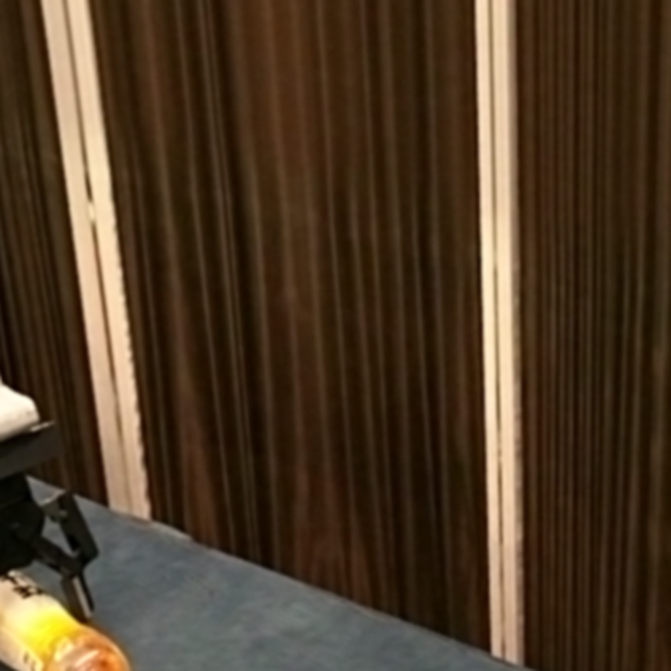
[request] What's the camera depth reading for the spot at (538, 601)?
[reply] About 1.90 m.
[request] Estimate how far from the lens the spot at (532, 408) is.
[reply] About 1.82 m.
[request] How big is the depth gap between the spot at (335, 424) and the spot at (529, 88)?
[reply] About 0.32 m.
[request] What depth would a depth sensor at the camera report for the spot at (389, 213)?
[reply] About 1.86 m.
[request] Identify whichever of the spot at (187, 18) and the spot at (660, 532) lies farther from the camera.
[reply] The spot at (187, 18).
